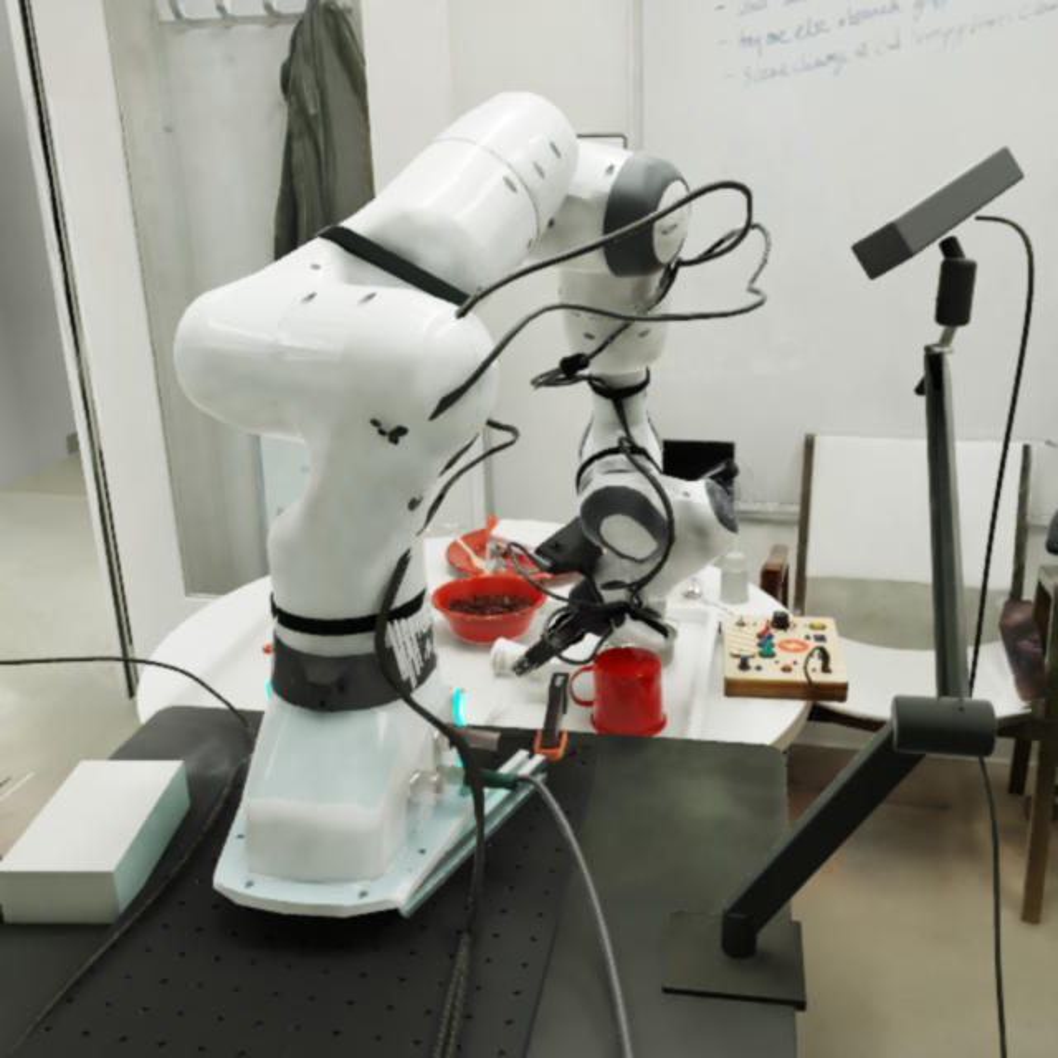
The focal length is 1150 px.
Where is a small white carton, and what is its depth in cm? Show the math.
Pixel: (66, 860)
Endpoints: (33, 922), (162, 760)
Size in the image = sqrt((162 - 33)^2 + (922 - 760)^2) = 207 px
Actual size ≈ 15.8 cm
Depth = focal length * actual size / size in the image = 1150 * 15.8 / 207 = 87.8 cm
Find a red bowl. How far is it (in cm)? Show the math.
Pixel: (514, 625)
Endpoints: (436, 609), (538, 609)
Size in the image = 538 - 436 = 102 px
Actual size ≈ 13.8 cm
Depth = focal length * actual size / size in the image = 1150 * 13.8 / 102 = 155.6 cm
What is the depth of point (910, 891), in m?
2.21
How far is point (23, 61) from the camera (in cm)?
254.8
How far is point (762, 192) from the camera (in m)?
2.36
